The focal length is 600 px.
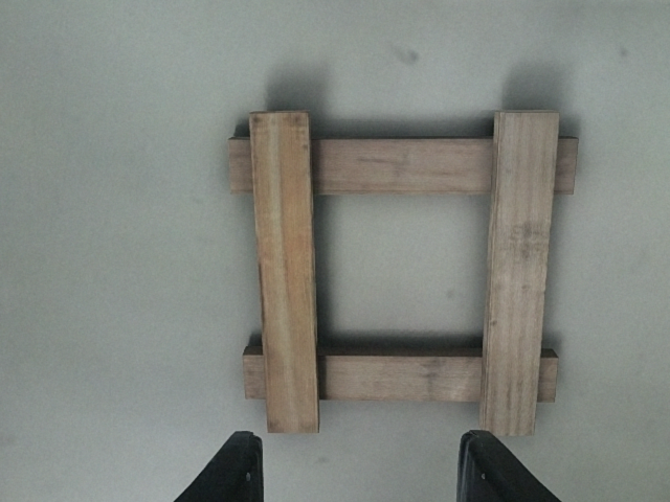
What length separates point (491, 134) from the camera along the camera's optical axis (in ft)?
0.636

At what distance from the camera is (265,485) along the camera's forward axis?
0.233 m

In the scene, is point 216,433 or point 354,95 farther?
point 216,433

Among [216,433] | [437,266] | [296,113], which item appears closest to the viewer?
[296,113]

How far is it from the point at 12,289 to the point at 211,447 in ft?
0.304

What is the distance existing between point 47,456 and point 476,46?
21.6 centimetres

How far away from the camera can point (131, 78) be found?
7.58 inches

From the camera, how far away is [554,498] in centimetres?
9.2

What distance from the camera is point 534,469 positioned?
228 millimetres

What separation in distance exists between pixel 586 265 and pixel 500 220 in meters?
0.042

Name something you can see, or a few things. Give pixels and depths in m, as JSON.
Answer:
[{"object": "brown wooden stick", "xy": [280, 191], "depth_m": 0.186}]

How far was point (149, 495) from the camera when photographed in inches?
9.30

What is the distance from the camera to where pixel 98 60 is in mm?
191

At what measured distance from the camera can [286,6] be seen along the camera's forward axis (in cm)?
18.5

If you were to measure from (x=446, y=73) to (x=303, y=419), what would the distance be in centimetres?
12.4

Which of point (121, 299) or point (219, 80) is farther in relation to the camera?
point (121, 299)

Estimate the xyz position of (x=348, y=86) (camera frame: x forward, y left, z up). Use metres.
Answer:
(0.191, -0.004, 0.052)

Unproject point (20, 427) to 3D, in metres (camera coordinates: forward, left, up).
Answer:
(0.229, 0.120, -0.067)
